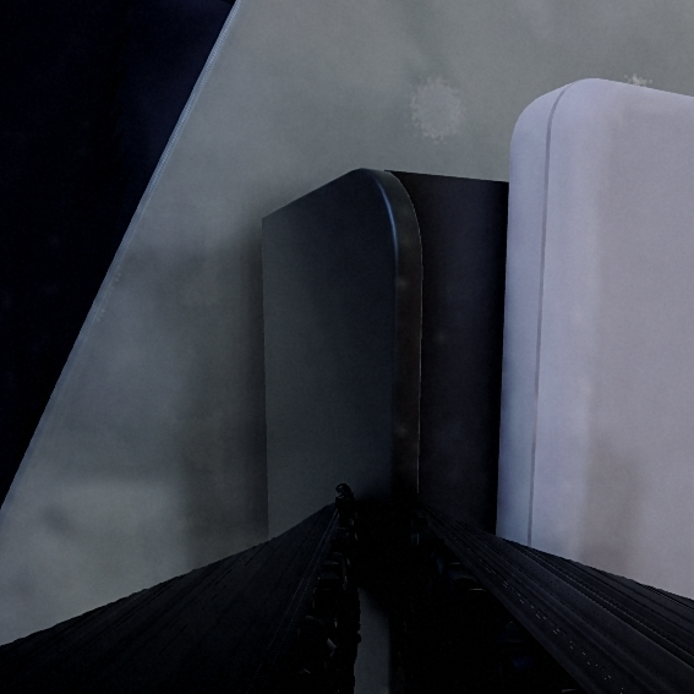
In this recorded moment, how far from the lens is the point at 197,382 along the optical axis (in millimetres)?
162

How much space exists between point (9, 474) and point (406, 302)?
34.8 centimetres

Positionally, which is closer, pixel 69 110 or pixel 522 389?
pixel 522 389

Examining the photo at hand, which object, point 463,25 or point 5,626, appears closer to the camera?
point 5,626

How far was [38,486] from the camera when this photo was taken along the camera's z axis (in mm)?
150

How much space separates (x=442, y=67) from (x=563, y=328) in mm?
133

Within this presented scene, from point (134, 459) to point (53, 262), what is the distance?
0.777 ft

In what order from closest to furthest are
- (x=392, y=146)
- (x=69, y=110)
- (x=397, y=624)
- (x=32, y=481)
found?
(x=397, y=624) → (x=32, y=481) → (x=392, y=146) → (x=69, y=110)

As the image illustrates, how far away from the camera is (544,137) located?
8.3cm

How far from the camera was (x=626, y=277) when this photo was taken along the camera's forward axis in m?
0.083

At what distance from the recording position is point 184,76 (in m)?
0.394

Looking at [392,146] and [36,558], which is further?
[392,146]

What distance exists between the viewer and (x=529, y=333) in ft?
0.289

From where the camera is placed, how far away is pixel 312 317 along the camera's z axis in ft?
0.355

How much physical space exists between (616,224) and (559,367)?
0.079ft

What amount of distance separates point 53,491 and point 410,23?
0.184 metres

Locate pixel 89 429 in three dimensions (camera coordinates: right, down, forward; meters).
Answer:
(-0.075, 0.024, 0.153)

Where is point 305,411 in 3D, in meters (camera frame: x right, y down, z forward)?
(-0.009, 0.015, 0.116)

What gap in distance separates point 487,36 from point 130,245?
0.462 ft

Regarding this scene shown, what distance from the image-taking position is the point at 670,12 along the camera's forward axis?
211 mm

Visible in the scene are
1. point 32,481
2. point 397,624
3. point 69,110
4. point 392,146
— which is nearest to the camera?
point 397,624

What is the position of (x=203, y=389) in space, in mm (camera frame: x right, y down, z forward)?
(-45, 14, 163)

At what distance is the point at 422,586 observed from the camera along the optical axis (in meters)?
0.056
